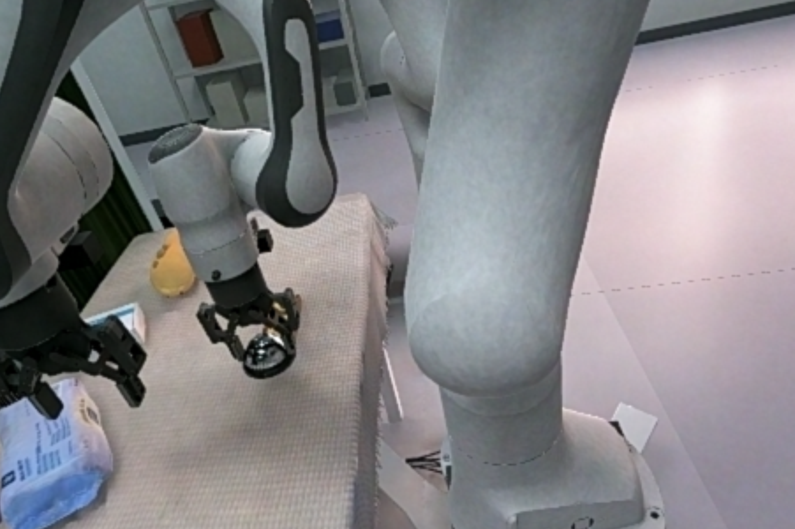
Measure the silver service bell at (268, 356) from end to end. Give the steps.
Actual size ~ 7.6 cm
Edges: (243, 356), (295, 356)
Size in pixels = 295 - 243 = 52 px
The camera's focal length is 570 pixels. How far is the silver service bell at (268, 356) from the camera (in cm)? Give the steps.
Depth = focal length * actual size / size in pixels = 570 * 7.6 / 52 = 83.3 cm
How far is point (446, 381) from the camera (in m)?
0.352
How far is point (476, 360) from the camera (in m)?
0.328
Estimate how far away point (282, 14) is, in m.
0.590
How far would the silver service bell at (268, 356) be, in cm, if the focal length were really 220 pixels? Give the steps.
Depth = focal length * actual size / size in pixels = 220 * 7.6 / 52 = 32.2 cm
